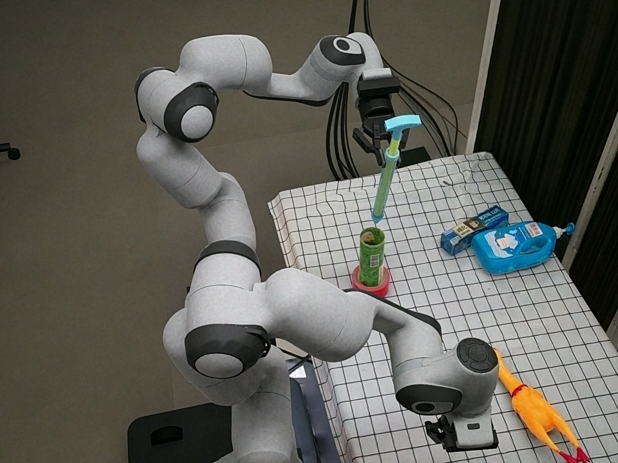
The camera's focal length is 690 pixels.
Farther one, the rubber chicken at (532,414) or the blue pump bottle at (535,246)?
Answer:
The blue pump bottle, it's more distant.
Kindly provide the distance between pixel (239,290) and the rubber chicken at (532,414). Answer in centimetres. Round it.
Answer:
Looks like 89 cm.
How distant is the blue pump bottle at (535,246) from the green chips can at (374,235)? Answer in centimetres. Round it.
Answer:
That's roughly 48 cm.
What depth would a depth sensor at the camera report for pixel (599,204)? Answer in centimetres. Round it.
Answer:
Close to 228 cm.
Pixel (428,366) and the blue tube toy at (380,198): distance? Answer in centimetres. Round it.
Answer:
That's roughly 54 cm.
